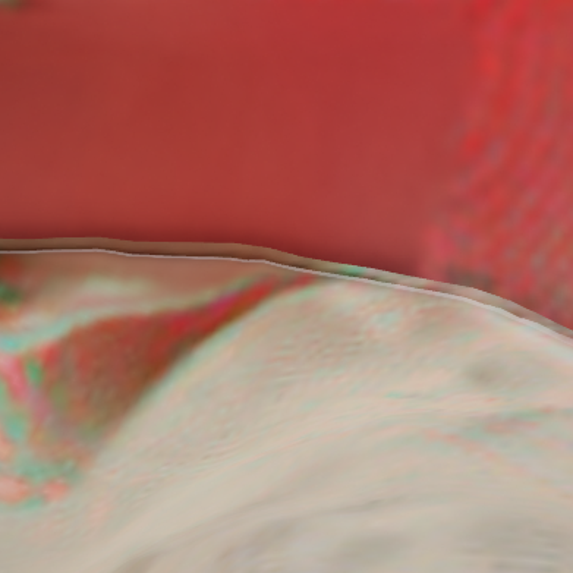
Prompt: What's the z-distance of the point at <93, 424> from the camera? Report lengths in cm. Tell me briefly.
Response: The scene depth at the point at <93, 424> is 19.1 cm.

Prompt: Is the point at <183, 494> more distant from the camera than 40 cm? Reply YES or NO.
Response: NO

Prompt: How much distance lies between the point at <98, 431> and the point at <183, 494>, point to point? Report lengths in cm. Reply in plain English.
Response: Straight-line distance, the point at <98, 431> to the point at <183, 494>: 3.7 cm.

